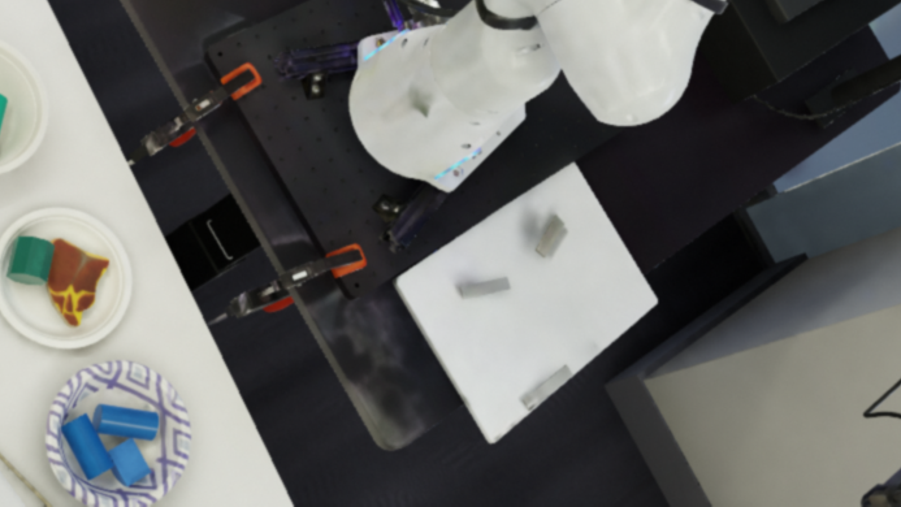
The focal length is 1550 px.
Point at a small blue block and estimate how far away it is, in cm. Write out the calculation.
Pixel: (128, 463)
Edges: (116, 445), (137, 480)
Size in pixels = sqrt((137 - 116)^2 + (480 - 445)^2) = 41 px
Physical size: about 4.1 cm
Depth = focal length * physical size / size in pixels = 1550 * 4.1 / 41 = 155.0 cm
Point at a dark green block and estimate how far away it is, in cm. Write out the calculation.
Pixel: (26, 259)
Edges: (25, 284), (36, 236)
Size in pixels = sqrt((36 - 25)^2 + (284 - 236)^2) = 49 px
Physical size: about 5.1 cm
Depth = focal length * physical size / size in pixels = 1550 * 5.1 / 49 = 161.3 cm
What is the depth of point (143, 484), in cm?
155.5
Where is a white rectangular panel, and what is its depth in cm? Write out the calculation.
Pixel: (572, 276)
Edges: (479, 221), (576, 372)
Size in pixels = sqrt((576 - 479)^2 + (372 - 221)^2) = 179 px
Physical size: about 20.0 cm
Depth = focal length * physical size / size in pixels = 1550 * 20.0 / 179 = 173.2 cm
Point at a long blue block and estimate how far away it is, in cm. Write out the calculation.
Pixel: (115, 419)
Edges: (92, 417), (158, 427)
Size in pixels = sqrt((158 - 92)^2 + (427 - 417)^2) = 67 px
Physical size: about 6.6 cm
Depth = focal length * physical size / size in pixels = 1550 * 6.6 / 67 = 152.7 cm
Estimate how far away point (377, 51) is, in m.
1.623
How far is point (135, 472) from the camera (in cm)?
155.8
